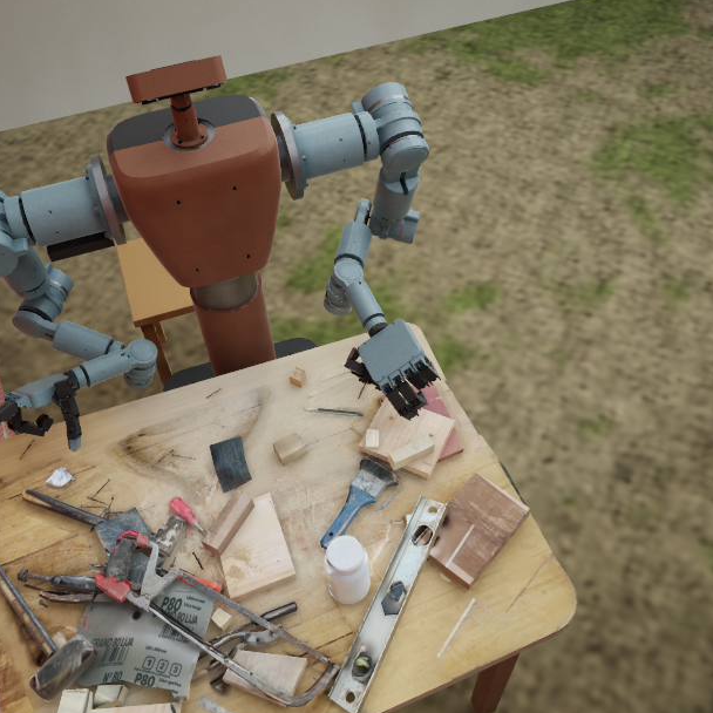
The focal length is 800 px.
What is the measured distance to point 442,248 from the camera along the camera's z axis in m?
2.975

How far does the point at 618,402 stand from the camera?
2.548 m

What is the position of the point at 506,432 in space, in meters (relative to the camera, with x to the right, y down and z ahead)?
(0.463, 0.234, 2.498)

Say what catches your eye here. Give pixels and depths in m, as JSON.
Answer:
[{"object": "light board", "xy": [259, 538], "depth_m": 1.495}, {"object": "hacksaw", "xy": [153, 583], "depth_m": 1.421}, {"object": "metal channel bar", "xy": [401, 568], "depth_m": 1.433}, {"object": "sledgehammer", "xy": [77, 650], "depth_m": 1.336}, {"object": "dark brown plank", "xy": [483, 537], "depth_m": 1.460}]

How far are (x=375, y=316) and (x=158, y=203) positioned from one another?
458mm

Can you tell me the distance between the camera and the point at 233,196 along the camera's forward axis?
1432mm

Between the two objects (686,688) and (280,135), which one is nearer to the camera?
(280,135)

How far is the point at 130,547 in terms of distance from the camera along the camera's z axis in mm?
1459

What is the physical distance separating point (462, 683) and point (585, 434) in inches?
33.38

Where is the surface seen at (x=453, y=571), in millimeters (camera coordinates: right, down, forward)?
(171, 380, 1424)

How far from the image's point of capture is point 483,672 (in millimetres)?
1793

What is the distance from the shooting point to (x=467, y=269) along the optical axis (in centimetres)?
290.8

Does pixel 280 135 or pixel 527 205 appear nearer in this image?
pixel 280 135

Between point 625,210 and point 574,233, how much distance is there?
0.244 metres

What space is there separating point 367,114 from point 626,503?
4.682ft

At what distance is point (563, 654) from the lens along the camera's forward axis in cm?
209.5

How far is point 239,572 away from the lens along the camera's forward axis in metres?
1.457

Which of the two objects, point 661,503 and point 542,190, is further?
point 542,190
